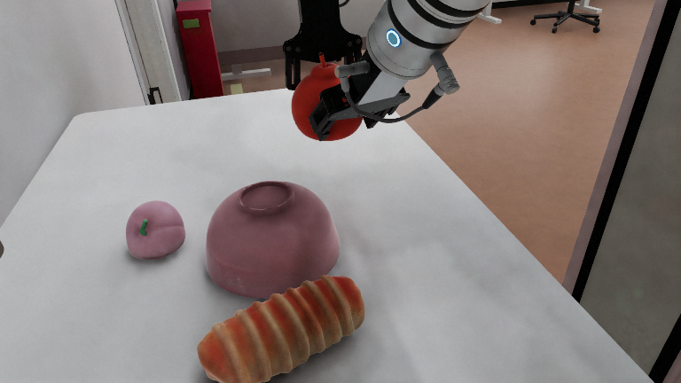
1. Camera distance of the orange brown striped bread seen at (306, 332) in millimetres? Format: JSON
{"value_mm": 361}
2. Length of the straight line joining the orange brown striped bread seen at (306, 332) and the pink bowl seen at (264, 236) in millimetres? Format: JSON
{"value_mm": 107}
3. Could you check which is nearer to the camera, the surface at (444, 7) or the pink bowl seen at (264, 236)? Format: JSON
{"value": "surface at (444, 7)"}
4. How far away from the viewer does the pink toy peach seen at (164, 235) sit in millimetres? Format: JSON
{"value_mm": 488}
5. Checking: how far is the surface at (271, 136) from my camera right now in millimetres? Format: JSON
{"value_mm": 756}
